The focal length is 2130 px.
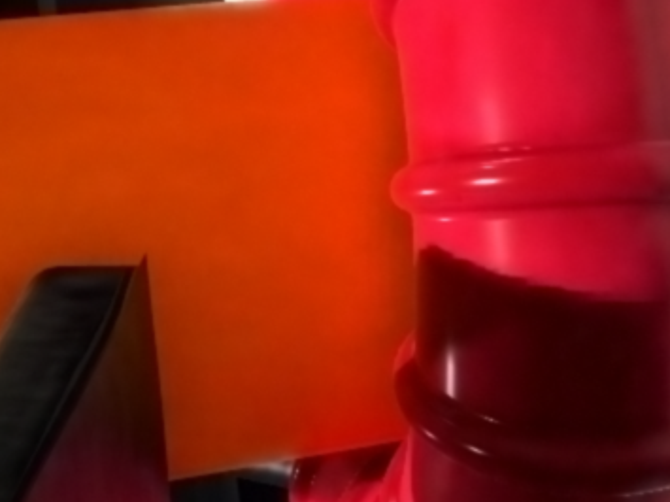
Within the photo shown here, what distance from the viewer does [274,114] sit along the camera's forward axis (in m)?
0.166

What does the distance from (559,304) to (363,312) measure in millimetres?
26

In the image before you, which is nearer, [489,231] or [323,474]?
[489,231]

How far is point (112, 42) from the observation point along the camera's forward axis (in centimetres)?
16.9

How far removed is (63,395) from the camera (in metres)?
0.123

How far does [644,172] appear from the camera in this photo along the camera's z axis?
14.1 centimetres

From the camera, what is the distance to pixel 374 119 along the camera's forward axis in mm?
167

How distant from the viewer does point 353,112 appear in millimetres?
167

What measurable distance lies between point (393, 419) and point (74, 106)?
3.6 centimetres

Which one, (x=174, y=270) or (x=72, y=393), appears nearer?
(x=72, y=393)

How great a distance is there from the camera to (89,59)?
0.549ft

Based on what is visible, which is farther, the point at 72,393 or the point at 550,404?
the point at 550,404

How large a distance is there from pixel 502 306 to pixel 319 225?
0.023 meters

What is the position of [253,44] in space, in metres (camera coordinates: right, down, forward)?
(-0.006, -0.016, 0.170)

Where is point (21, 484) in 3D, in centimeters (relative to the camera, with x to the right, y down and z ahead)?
(-1.6, 1.2, 11.4)

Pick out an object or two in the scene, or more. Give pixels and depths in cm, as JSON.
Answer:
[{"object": "pink ring", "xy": [595, 212], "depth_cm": 14.3}]

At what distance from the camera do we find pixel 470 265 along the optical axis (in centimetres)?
14.7
